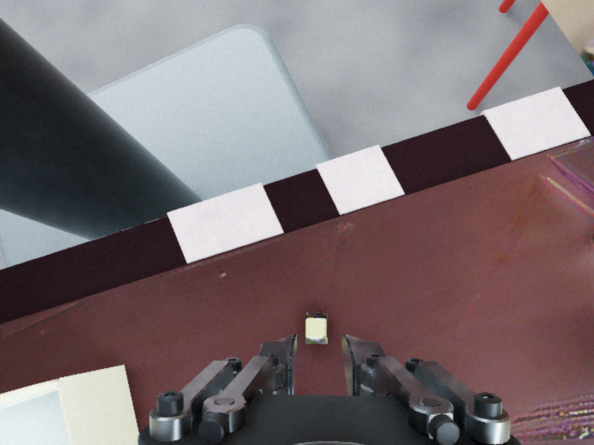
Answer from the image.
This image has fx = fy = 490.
Query: Need the farther of pixel (108,378) and pixel (380,77) from the camera.
Result: pixel (380,77)
Query: I want to know how far pixel (363,11) is from the small pale yellow block at (319,331). [inches] Just the number.
Result: 40.5
Query: the small pale yellow block at (319,331) further from lens than pixel (348,37)
Result: no
